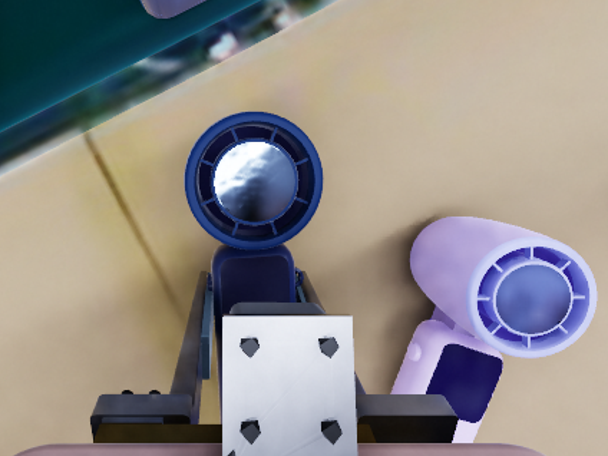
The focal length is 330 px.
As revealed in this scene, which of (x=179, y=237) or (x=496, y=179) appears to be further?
(x=496, y=179)

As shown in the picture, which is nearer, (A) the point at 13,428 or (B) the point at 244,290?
(B) the point at 244,290

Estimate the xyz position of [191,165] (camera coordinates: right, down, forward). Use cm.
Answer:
(-4.4, -2.4, 11.4)

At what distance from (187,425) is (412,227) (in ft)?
0.548

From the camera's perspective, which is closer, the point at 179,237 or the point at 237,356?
the point at 237,356

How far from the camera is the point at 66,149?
0.161 meters

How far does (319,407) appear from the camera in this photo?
3.02 inches

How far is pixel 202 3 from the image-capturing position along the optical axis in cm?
17.5

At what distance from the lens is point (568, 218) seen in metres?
0.245

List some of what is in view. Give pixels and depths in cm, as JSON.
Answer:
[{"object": "light purple handheld fan", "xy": [482, 270], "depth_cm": 16.7}, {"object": "dark blue handheld fan", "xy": [267, 181], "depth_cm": 12.3}]

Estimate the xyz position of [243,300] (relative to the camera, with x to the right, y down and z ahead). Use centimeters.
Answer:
(-3.1, 2.9, 14.7)

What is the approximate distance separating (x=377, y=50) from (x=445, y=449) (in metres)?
0.191

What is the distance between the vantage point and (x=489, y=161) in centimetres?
22.9

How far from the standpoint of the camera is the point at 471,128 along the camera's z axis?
223 millimetres

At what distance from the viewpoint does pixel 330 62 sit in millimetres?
195

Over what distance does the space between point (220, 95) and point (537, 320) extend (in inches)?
7.22

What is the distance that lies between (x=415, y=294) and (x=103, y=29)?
0.247 m

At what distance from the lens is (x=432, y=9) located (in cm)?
20.8
